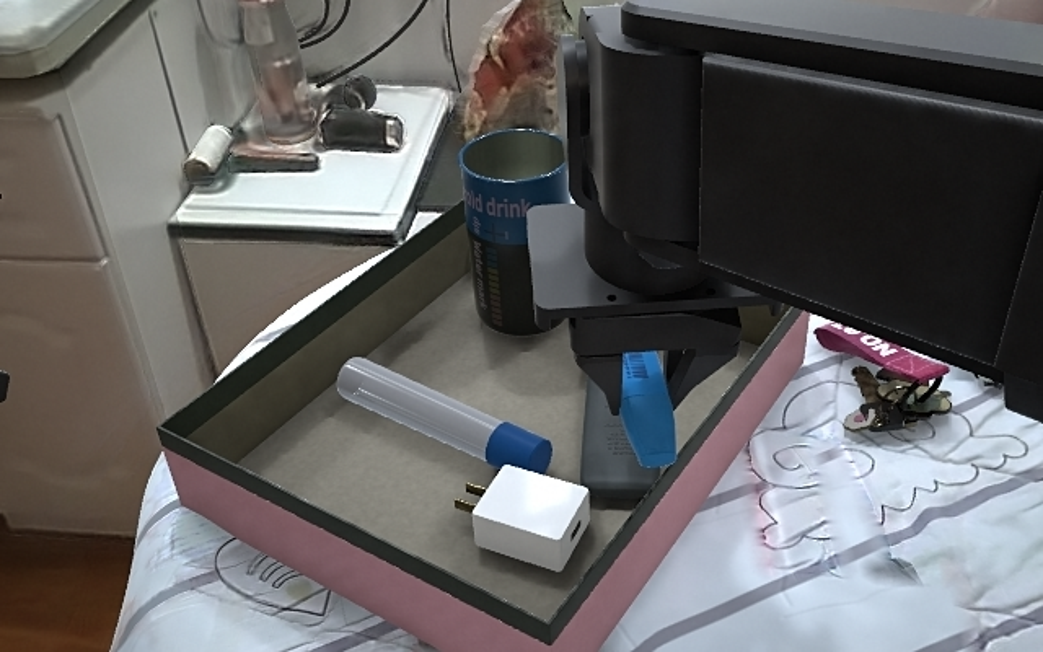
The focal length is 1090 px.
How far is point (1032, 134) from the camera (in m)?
0.233
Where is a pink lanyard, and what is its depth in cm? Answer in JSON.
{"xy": [902, 370], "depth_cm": 60.7}
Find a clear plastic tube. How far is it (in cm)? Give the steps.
Location: (383, 390)
Endpoints: (407, 426), (425, 386)
Apparent size = √((425 − 407)² + (426 − 386)²) = 44 px
Real size ≈ 2.5 cm
Distance from the camera = focal length × real size / apparent size = 1090 × 2.5 / 44 = 61.9 cm
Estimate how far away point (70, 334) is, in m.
1.341
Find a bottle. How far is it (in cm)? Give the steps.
Location: (272, 74)
Endpoints: (252, 75), (303, 64)
Apparent size = √((303 − 252)² + (75 − 64)²) = 52 px
Real size ≈ 7.1 cm
Distance from the camera = focal length × real size / apparent size = 1090 × 7.1 / 52 = 148.8 cm
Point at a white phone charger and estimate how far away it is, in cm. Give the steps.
Location: (548, 522)
Endpoints: (479, 500), (582, 532)
Apparent size = √((582 − 479)² + (532 − 500)²) = 108 px
Real size ≈ 5.4 cm
Distance from the camera = focal length × real size / apparent size = 1090 × 5.4 / 108 = 54.5 cm
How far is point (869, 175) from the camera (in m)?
0.269
